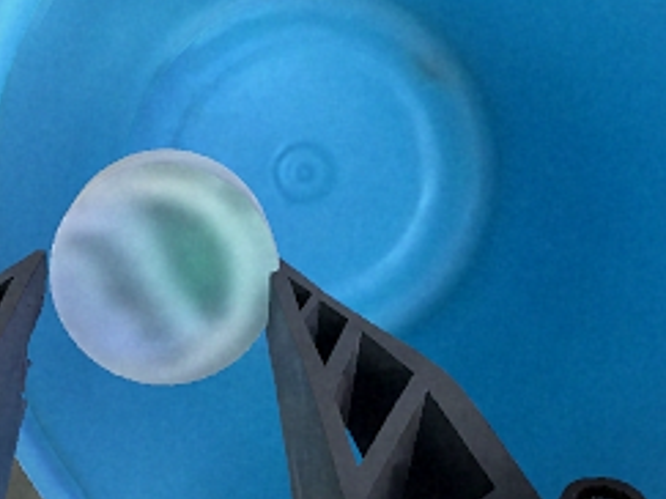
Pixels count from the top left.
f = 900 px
camera distance: the bottle cap seen at column 143, row 267 less than point column 456, row 341?
Answer: Yes
does the camera sit more than 10 cm from point column 546, row 4
Answer: Yes
Guess how far point column 470, row 283 is from the lens.
Answer: ~37.5 cm
Tell me the depth offset from point column 28, row 327 to point column 256, row 124.
Answer: ~24.6 cm
